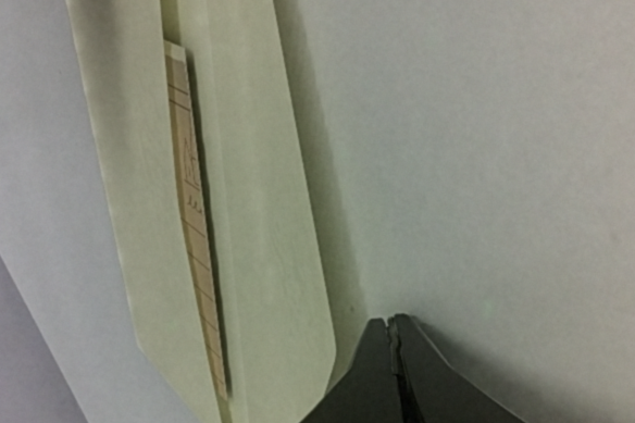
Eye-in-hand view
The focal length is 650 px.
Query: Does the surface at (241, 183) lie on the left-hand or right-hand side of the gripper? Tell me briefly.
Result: I'd say left.
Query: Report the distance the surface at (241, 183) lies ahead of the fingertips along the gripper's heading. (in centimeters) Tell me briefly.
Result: The surface at (241, 183): 4.6 centimeters.
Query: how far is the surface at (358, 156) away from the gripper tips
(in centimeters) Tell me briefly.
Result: The fingertips are 4.1 centimeters from the surface at (358, 156).
